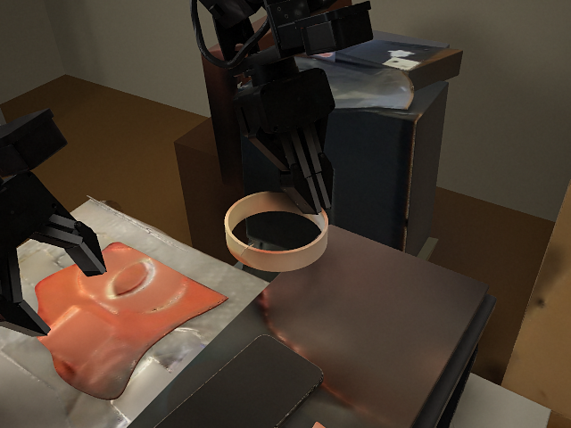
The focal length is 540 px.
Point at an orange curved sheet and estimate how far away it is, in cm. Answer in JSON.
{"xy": [137, 292], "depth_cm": 73.1}
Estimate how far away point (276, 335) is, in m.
0.497
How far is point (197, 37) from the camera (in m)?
0.529
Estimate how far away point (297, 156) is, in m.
0.519
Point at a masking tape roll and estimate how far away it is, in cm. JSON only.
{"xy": [313, 251], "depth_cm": 50.2}
